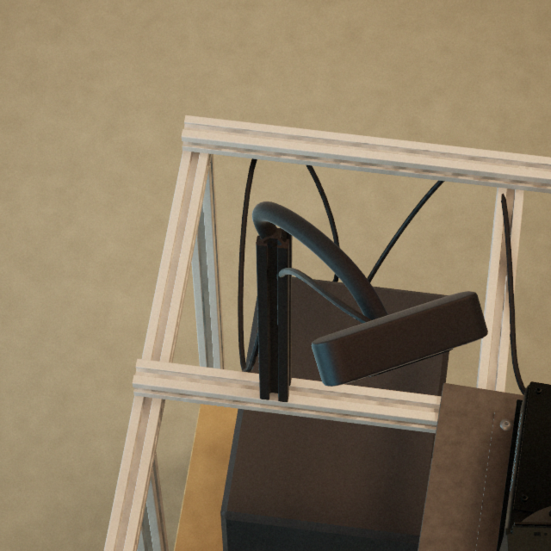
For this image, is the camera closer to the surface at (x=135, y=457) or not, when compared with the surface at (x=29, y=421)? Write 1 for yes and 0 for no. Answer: 1
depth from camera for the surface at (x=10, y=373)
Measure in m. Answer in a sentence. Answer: That's 2.12 m.
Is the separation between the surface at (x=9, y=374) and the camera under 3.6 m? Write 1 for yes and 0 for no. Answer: 1
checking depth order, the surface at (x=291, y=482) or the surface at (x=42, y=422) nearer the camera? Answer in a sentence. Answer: The surface at (x=291, y=482) sits closer.
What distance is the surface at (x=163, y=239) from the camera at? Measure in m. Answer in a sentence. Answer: That's 2.20 m.
